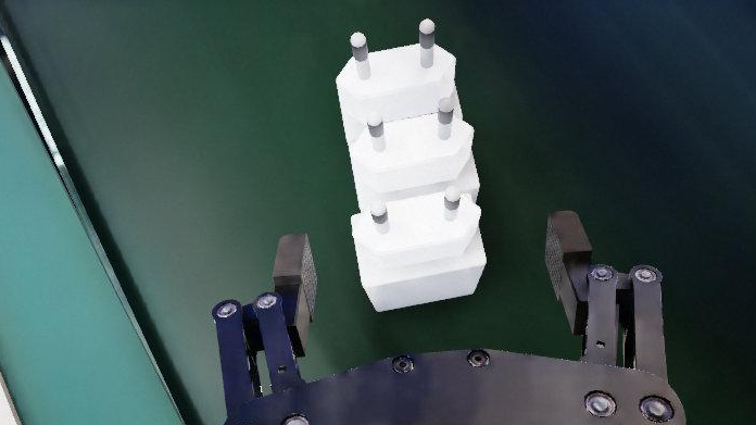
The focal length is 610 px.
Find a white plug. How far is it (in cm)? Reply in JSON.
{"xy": [390, 235], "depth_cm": 16.1}
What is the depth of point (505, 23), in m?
0.253
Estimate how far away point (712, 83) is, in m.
0.241
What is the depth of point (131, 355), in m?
0.211
